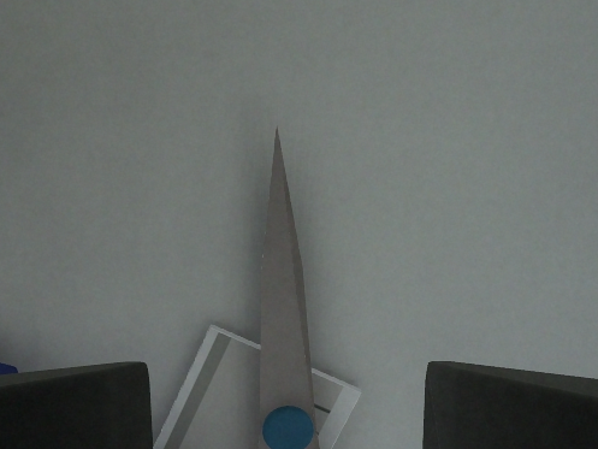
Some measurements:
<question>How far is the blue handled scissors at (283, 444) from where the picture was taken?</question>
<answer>By my estimate, the blue handled scissors at (283, 444) are 15.6 centimeters from the camera.</answer>
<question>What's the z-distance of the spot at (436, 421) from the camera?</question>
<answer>The depth of the spot at (436, 421) is 7.5 centimeters.</answer>
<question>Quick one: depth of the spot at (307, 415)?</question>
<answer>From where the picture was taken, the spot at (307, 415) is about 15.5 centimeters away.</answer>
